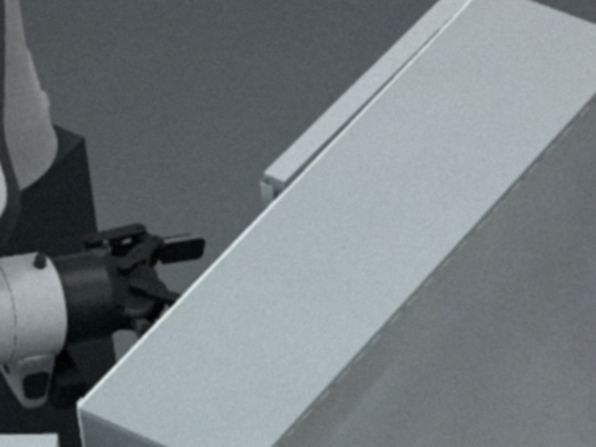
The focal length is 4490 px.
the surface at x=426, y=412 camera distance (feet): 12.2
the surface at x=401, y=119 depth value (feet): 12.4
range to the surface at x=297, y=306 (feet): 11.8
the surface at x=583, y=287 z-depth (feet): 12.8
